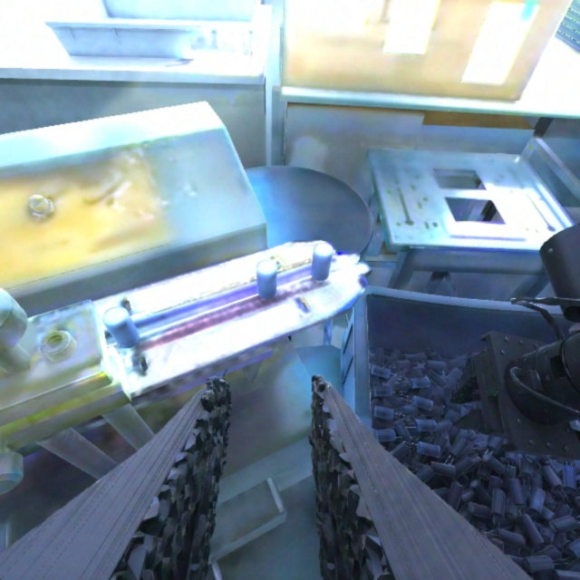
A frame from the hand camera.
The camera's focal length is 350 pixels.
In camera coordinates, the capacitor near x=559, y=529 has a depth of 38.3 cm.
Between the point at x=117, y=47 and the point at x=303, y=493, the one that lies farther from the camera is the point at x=117, y=47.
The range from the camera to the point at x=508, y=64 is 66.9 cm.
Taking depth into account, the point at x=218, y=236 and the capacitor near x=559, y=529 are 47.8 cm apart.
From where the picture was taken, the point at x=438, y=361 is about 52.3 cm away.
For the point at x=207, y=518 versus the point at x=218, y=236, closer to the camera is the point at x=207, y=518.
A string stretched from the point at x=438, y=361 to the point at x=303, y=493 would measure 26.8 cm.
